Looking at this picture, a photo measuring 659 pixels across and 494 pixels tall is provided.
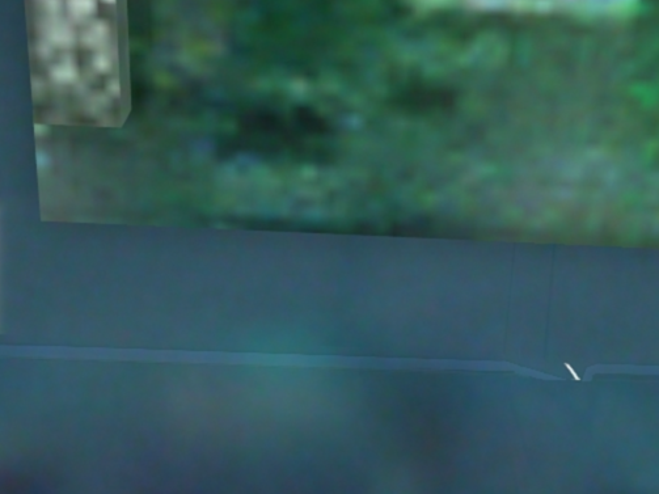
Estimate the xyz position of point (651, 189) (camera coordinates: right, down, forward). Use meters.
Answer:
(0.029, -0.005, 0.108)

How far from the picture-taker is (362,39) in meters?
0.102

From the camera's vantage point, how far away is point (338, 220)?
0.110 m

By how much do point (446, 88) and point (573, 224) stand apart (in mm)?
18

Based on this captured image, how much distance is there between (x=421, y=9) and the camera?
10.1cm

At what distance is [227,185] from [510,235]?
27 mm

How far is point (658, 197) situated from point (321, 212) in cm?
3.1

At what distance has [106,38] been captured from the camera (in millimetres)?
99

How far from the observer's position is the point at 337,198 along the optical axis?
4.31 inches

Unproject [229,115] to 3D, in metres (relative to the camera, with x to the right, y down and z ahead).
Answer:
(-0.009, -0.012, 0.106)

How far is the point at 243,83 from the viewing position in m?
0.105

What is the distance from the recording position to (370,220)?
0.110 m

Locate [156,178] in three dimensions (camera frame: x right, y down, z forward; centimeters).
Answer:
(-1.6, -0.6, 10.9)

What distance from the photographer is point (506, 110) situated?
0.344 ft

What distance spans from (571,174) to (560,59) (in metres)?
0.011

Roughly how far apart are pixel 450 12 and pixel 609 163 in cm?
2.0

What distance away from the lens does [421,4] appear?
0.331 ft

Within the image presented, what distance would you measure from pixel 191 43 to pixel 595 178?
0.125 ft
